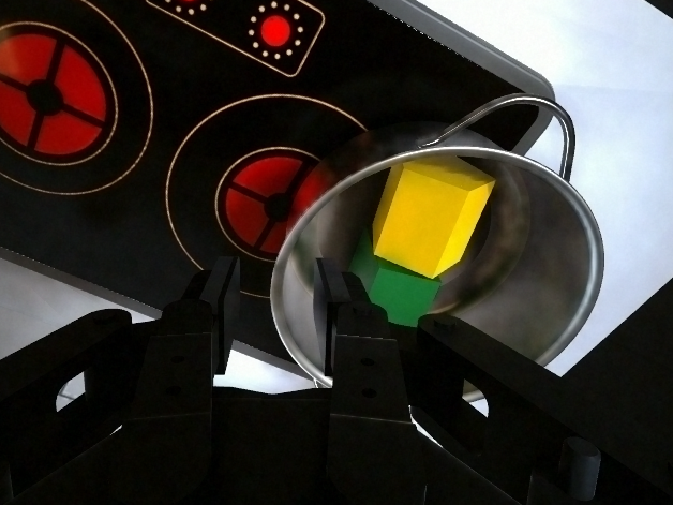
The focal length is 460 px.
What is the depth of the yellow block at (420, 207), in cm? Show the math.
Actual size ~ 3.9 cm
Edge pixels: (382, 191), (473, 230)
Size in pixels = sqrt((473 - 382)**2 + (230 - 191)**2) = 99 px
Depth = focal length * actual size / size in pixels = 460 * 3.9 / 99 = 18.1 cm
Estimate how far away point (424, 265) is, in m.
0.178
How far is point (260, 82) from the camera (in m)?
0.188
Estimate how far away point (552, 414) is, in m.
0.077
